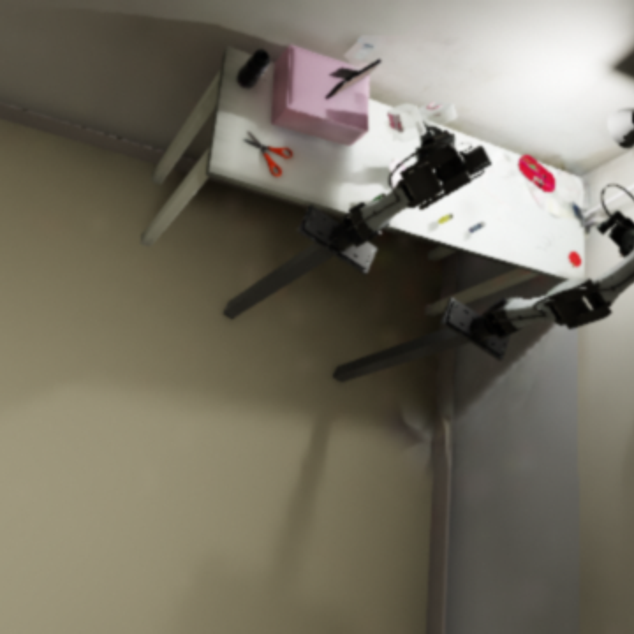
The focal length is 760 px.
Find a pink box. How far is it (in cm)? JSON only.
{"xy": [307, 74], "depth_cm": 187.9}
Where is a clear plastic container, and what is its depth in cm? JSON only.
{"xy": [405, 129], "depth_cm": 188.2}
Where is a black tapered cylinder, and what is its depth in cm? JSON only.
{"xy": [249, 78], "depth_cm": 186.3}
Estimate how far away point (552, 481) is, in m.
2.295
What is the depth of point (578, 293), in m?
1.638
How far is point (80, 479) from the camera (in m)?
2.274
